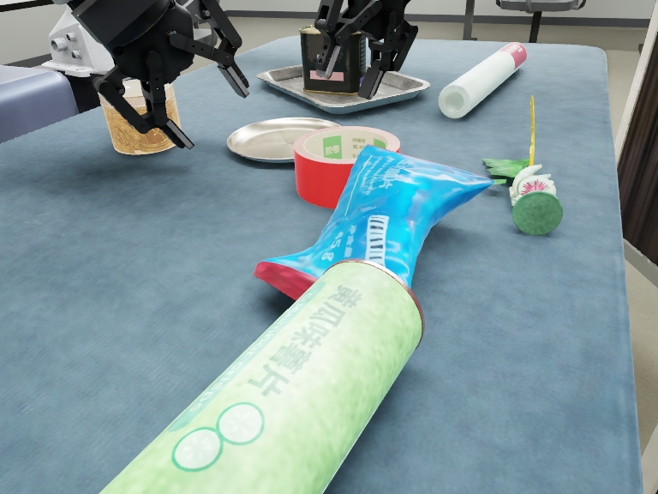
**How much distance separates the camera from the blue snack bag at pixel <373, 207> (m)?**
About 0.348 m.

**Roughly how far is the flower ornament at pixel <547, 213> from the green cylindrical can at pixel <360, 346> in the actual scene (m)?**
About 0.243 m.

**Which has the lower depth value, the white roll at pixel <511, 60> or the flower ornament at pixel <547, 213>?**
The flower ornament.

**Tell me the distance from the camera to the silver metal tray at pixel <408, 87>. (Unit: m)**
About 0.771 m.

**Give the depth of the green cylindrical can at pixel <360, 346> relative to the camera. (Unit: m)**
About 0.224 m.

